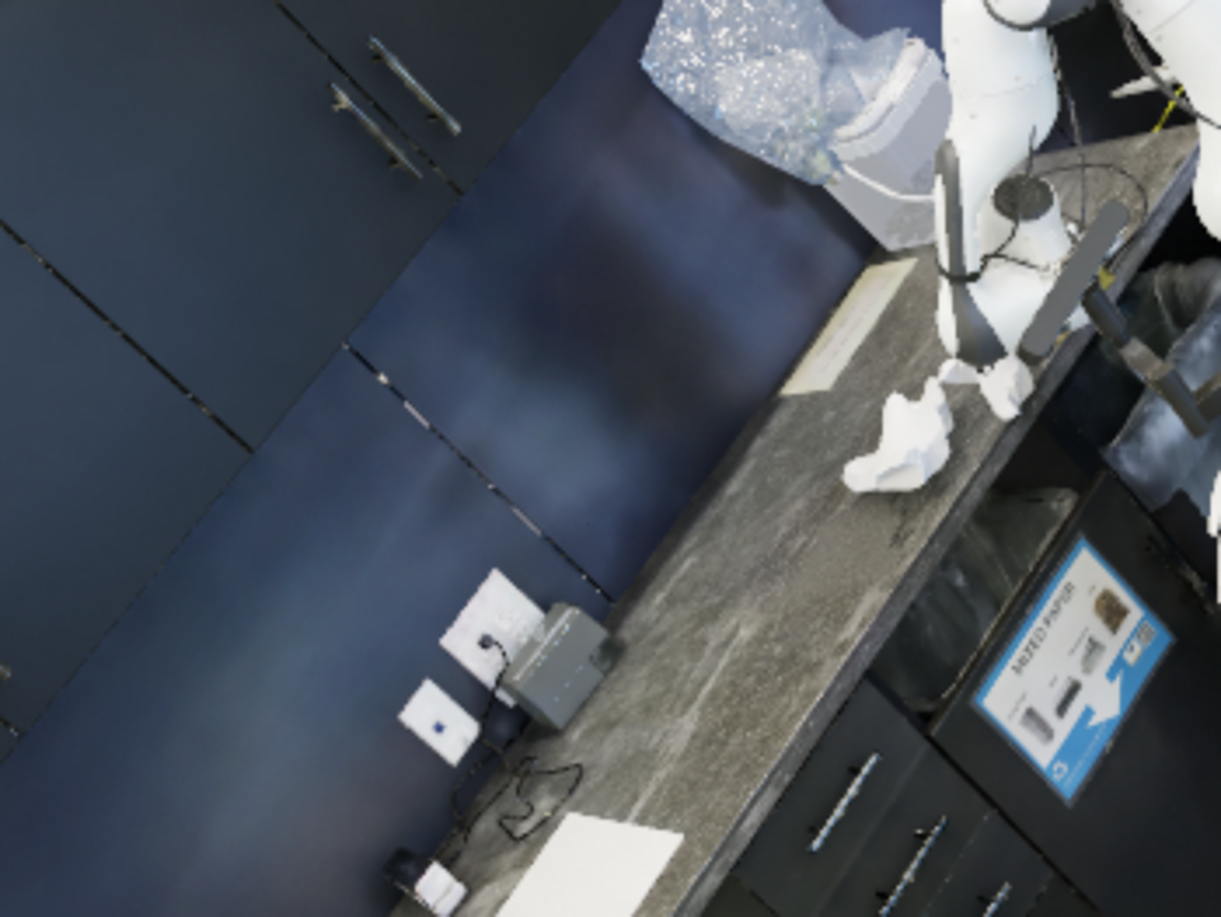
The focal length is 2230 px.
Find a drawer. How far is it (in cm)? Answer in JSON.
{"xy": [800, 835], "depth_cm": 275.8}
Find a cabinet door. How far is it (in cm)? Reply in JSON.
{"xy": [1128, 667], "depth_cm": 303.0}
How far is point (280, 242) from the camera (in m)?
2.668
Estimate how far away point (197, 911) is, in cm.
298.7
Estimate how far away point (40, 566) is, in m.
2.534
